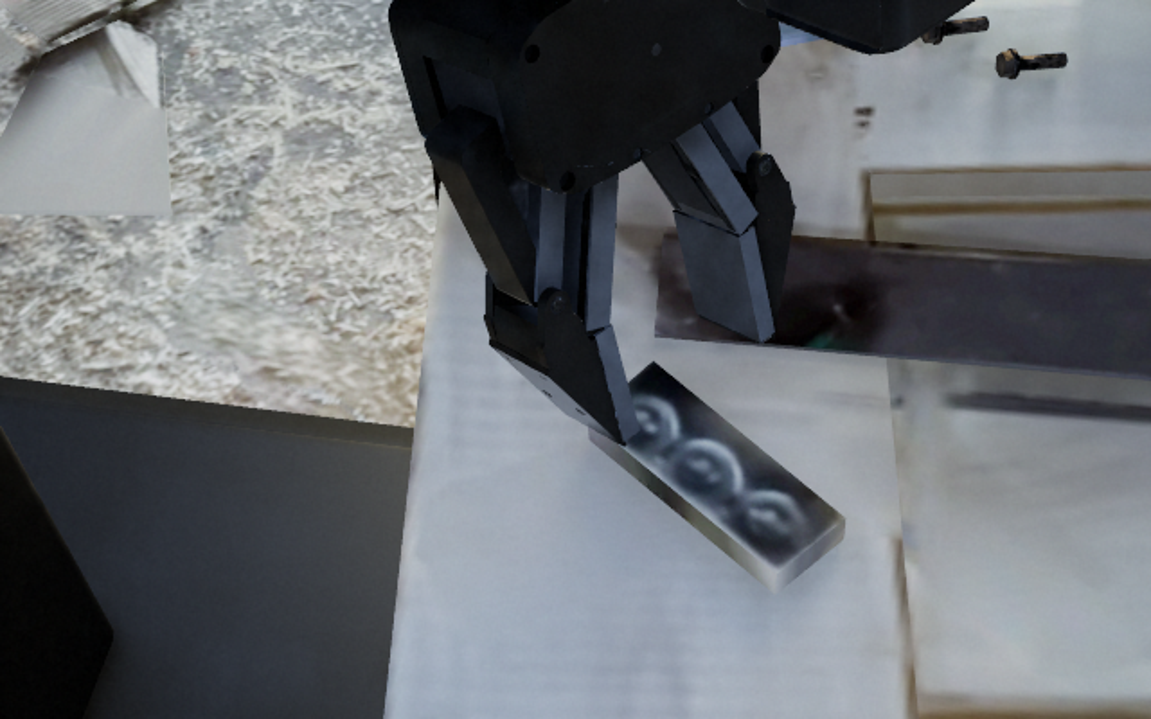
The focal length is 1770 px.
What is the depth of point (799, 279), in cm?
56.0
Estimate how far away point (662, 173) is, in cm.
48.2
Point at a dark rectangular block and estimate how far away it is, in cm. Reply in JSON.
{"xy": [722, 493], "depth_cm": 50.1}
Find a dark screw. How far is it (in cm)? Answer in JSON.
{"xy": [1006, 69], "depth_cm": 60.6}
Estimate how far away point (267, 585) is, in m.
1.271
